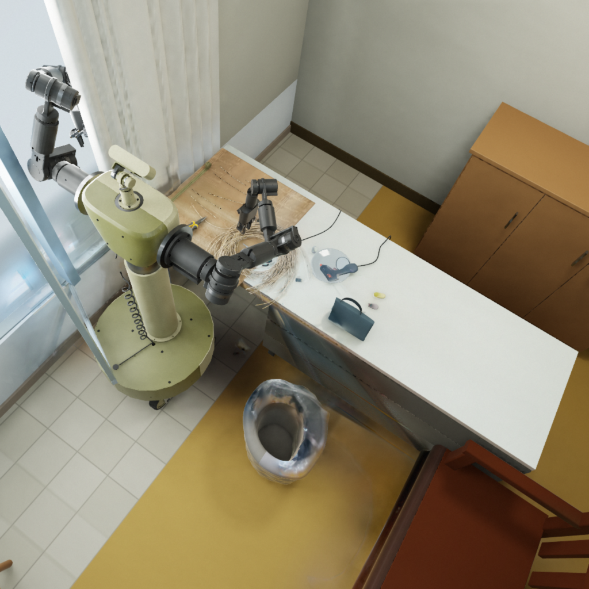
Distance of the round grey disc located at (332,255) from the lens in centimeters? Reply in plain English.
Maybe 233 cm.

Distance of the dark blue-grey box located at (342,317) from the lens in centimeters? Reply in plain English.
Maybe 208 cm.

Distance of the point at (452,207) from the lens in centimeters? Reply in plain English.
Maybe 275 cm.

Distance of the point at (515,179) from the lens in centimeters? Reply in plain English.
Maybe 240 cm.

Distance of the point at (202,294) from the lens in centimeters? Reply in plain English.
Maybe 295 cm.

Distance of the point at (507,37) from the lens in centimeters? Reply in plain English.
Maybe 240 cm.

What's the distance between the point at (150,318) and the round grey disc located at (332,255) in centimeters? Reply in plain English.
Looks like 90 cm.

